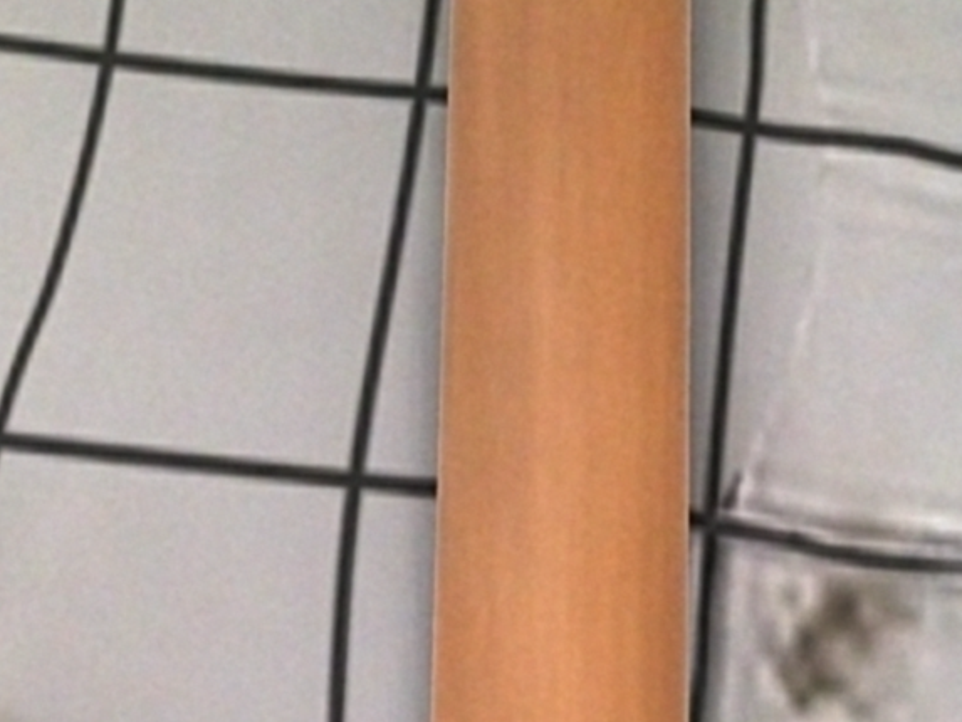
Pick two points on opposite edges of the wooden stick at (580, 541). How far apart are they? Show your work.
Actual size ~ 2.6 cm
Endpoints: (436, 541), (688, 542)
Apparent size = sqrt((688 - 436)**2 + (542 - 541)**2) = 252 px
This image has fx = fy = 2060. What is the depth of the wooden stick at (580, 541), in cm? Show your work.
Depth = focal length * actual size / apparent size = 2060 * 2.6 / 252 = 21.3 cm
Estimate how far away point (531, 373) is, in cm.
20.6
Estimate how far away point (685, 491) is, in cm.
21.3
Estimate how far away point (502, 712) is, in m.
0.201
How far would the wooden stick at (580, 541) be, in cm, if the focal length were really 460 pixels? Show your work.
Depth = focal length * actual size / apparent size = 460 * 2.6 / 252 = 4.7 cm
